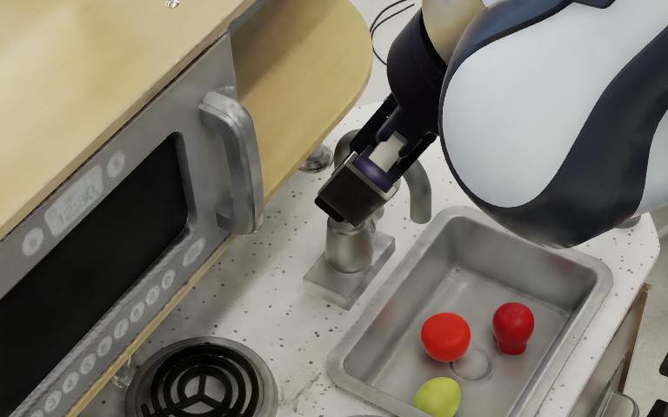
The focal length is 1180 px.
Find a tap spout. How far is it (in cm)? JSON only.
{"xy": [423, 201], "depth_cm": 99.8}
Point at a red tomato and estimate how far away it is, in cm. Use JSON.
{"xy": [438, 331], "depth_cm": 112.3}
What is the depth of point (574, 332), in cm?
107.6
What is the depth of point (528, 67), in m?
0.430
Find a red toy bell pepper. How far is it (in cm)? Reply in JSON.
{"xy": [514, 339], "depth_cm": 112.1}
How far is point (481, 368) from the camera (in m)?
1.136
